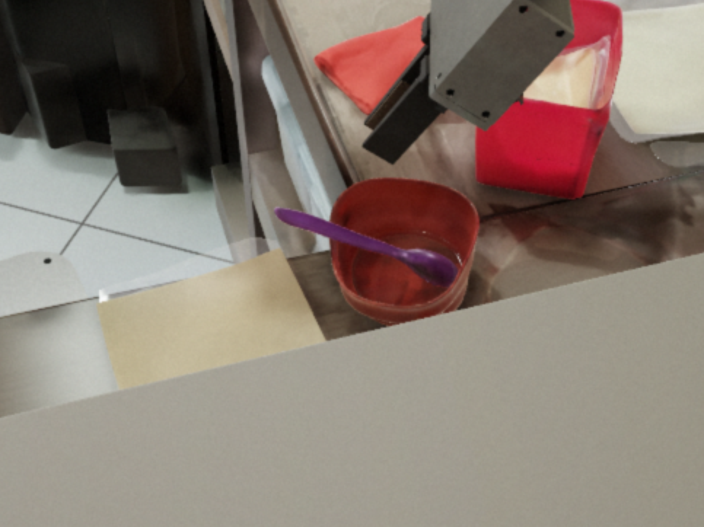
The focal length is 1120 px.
1. Which one's nearer, point (628, 424) or the purple plastic spoon at (426, 268)? Answer in JSON.
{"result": "point (628, 424)"}
2. Report the depth value at point (526, 469). Answer in cm. Answer in JSON.
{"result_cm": 45.7}
3. Depth reading at point (427, 468) in cm? Answer in JSON.
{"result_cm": 45.8}
4. distance camera point (0, 478)
Answer in cm. Answer in JSON.
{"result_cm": 45.6}
5. What's the z-distance of point (465, 77) from the camera in cm? Answer in JSON.
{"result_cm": 66.0}
6. Between point (465, 77) and the purple plastic spoon at (426, 268), how far is it in cm? Answer in JSON.
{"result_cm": 27.1}
7. Is it more than 100 cm from the camera to point (693, 300)? Answer in JSON.
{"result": false}
